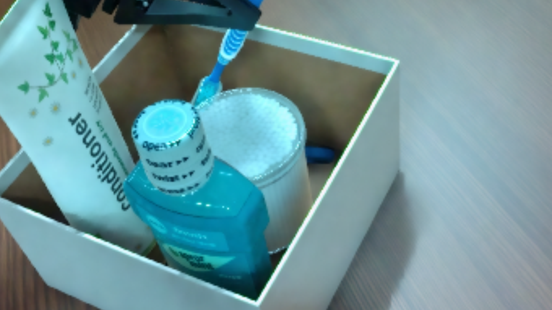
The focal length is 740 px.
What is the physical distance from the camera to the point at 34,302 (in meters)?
0.49

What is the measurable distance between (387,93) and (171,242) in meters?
0.16

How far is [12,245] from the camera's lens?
0.53 metres

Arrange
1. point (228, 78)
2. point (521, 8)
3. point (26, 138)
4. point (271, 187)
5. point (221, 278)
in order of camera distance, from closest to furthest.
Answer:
point (26, 138) → point (221, 278) → point (271, 187) → point (228, 78) → point (521, 8)

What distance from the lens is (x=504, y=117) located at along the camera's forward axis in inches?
21.39

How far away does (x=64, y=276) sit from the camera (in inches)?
18.32

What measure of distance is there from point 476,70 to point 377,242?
18.0cm

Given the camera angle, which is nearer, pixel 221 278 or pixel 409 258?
pixel 221 278

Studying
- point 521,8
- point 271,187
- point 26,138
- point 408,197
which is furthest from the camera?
point 521,8

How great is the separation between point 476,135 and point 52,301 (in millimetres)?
318

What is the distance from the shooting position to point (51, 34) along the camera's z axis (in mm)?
368

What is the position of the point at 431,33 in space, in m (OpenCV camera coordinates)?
(0.130, -0.102, 0.614)

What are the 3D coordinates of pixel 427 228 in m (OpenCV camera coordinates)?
(0.101, 0.049, 0.489)

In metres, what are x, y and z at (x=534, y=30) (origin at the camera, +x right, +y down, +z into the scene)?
(0.212, -0.102, 0.600)

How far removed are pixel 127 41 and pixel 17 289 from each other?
0.18 meters

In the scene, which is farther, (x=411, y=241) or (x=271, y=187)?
(x=411, y=241)

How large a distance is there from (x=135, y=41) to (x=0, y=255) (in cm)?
17.9

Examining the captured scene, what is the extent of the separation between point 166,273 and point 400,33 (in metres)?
0.34

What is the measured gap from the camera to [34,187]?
1.505 ft

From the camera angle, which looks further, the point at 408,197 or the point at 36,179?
the point at 408,197

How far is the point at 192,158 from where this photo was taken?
0.34 metres

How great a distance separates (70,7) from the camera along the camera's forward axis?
1.301 feet

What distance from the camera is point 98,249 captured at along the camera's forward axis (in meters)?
0.40
